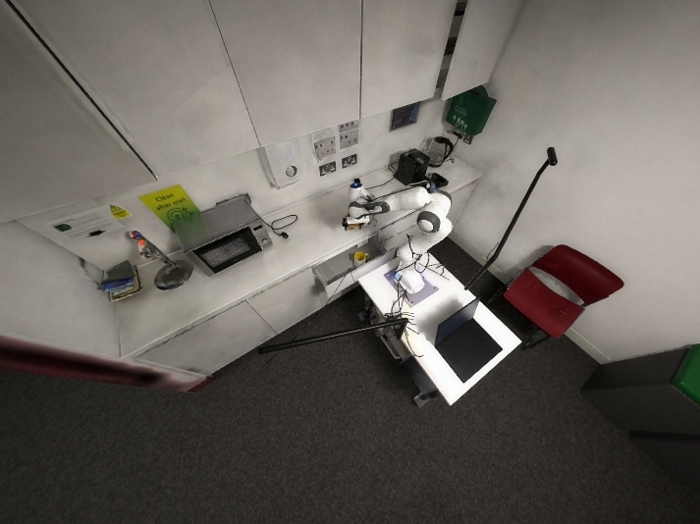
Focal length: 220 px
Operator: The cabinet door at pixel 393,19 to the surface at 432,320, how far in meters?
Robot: 1.58
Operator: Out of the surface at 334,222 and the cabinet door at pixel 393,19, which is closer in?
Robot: cabinet door at pixel 393,19
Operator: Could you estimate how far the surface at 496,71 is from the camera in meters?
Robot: 1.56
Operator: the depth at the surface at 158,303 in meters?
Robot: 1.33
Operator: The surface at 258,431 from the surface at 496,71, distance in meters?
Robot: 3.25
